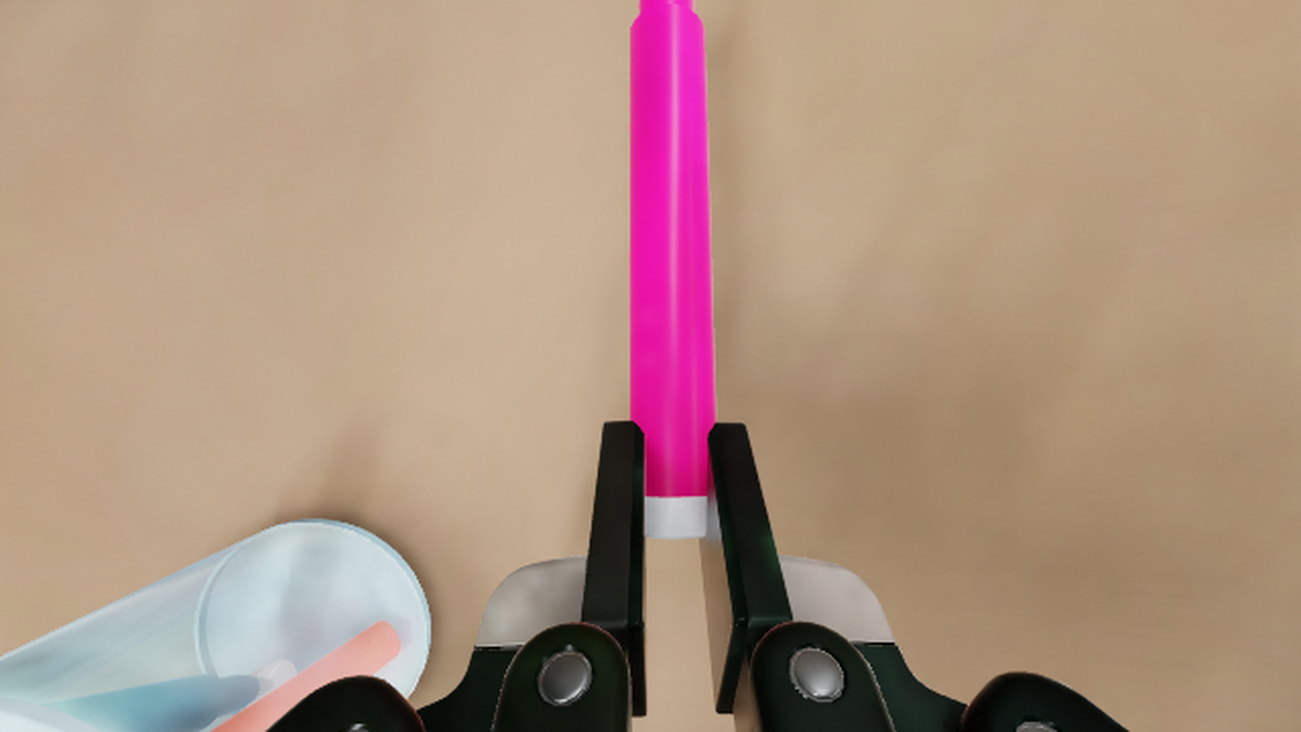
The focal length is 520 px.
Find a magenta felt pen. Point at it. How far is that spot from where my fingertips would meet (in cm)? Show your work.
Where the fingertips would meet: pixel (672, 463), depth ≈ 9.3 cm
Magenta felt pen: pixel (682, 364), depth ≈ 8.3 cm
Forward = object depth - fingertip depth = 8.3 - 9.3 = -1.0 cm
Right of the fingertips ≈ 0.1 cm
Down from the fingertips ≈ -1.8 cm
Distance = √(forward² + right² + down²) = √((-1.0)² + 0.1² + (-1.8)²) = 2.1 cm
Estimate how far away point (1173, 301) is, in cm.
18.4
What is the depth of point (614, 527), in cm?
6.7
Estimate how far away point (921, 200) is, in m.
0.18
